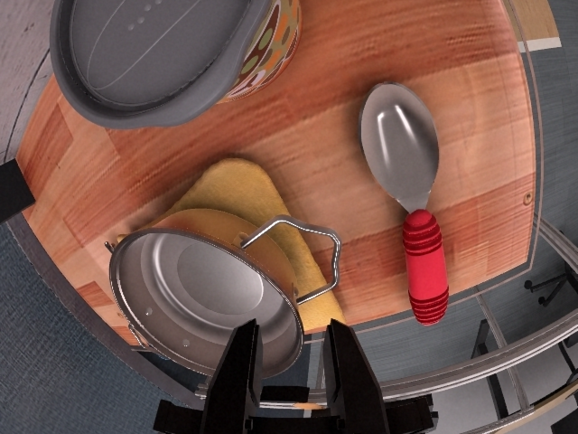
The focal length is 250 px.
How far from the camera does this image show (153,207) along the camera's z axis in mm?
131

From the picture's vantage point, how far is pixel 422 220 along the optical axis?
3.85 inches

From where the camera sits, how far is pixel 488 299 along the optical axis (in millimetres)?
1094

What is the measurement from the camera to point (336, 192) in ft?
0.370

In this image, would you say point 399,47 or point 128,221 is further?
point 128,221

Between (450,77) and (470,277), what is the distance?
0.119m

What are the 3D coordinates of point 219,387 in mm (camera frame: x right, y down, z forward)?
(-23, 57, 68)

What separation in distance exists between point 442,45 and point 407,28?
0.016 meters

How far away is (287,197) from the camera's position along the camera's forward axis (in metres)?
0.117

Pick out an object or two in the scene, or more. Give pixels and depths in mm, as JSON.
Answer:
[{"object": "pot", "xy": [191, 300], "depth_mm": 143}, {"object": "spoon", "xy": [405, 169], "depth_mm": 98}]

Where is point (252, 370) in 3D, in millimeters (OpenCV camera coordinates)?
(-13, 54, 76)

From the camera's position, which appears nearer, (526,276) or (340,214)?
(340,214)

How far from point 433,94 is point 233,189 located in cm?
9.8

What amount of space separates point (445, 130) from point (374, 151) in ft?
0.119

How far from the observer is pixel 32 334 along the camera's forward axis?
137 mm

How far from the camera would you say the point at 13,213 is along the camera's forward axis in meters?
0.123

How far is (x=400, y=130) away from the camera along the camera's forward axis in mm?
93

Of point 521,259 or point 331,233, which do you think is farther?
point 521,259
